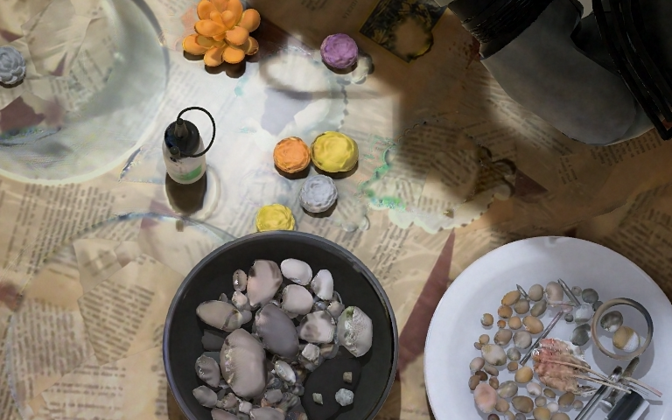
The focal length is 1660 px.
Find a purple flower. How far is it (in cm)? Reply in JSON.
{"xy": [331, 47], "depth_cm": 117.8}
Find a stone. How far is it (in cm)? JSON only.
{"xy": [203, 367], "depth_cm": 109.3}
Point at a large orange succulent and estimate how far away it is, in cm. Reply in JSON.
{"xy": [221, 41], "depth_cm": 117.9}
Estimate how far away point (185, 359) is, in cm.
110.2
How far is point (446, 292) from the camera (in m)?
1.130
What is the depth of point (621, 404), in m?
1.116
